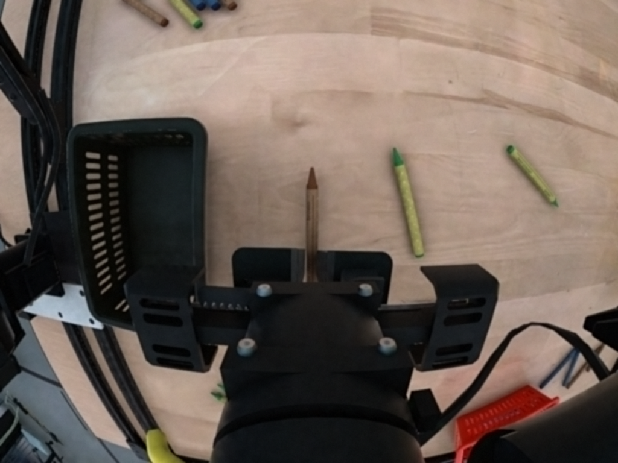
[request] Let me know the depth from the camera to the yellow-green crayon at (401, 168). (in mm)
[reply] 206 mm
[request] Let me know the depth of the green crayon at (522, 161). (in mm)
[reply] 202 mm
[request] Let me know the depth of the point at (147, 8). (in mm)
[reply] 166 mm
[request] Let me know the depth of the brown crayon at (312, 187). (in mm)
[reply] 180 mm
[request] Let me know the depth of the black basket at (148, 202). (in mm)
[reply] 220 mm
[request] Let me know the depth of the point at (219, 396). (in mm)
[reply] 281 mm
